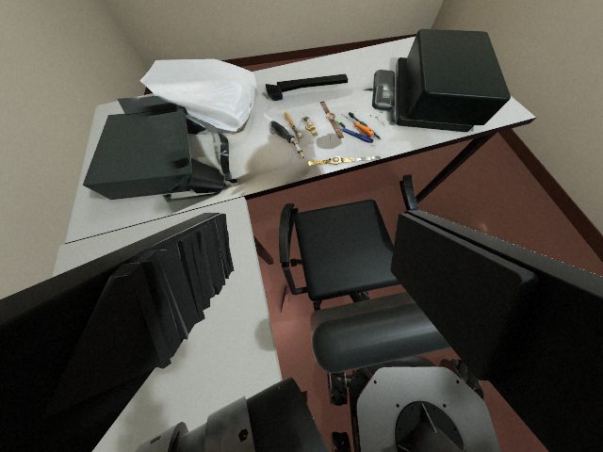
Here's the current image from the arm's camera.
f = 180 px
How much should the hand move in the plane normal to the approach direction to point right at the point at <317, 330>, in centimeters? Count right and up as positive. (1.6, -21.5)
How far forward until the jaws are level with the point at <317, 330>, in centimeters? 15.2
